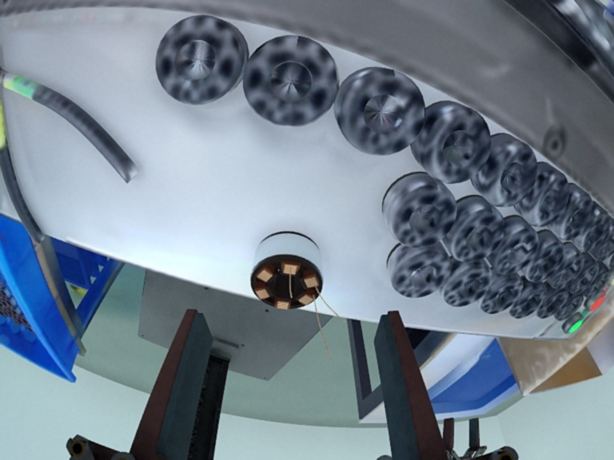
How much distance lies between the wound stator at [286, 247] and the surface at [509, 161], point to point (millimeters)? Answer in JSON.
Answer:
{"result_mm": 112}
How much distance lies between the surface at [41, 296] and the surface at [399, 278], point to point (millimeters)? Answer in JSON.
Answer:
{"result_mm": 573}
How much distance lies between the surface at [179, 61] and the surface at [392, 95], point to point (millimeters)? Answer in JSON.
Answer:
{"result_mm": 81}
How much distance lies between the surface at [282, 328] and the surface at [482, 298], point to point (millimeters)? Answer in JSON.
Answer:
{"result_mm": 786}
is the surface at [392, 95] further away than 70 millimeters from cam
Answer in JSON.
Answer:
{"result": true}
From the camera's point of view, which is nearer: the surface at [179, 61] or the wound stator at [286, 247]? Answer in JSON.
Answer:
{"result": "surface at [179, 61]"}
